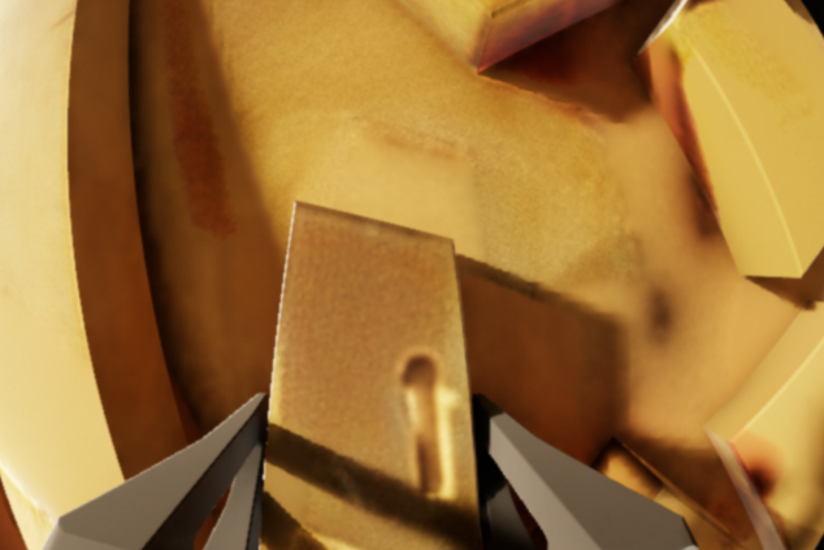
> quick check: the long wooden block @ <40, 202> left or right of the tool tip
Left for the long wooden block @ <40, 202>.
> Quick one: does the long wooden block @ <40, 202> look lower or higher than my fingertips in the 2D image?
The long wooden block @ <40, 202> is higher in the 2D image.
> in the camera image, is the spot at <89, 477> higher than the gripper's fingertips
No.
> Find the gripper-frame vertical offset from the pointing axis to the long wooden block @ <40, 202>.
Around 2.5 inches up, I think.
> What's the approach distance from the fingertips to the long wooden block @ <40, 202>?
It's 0.7 inches.
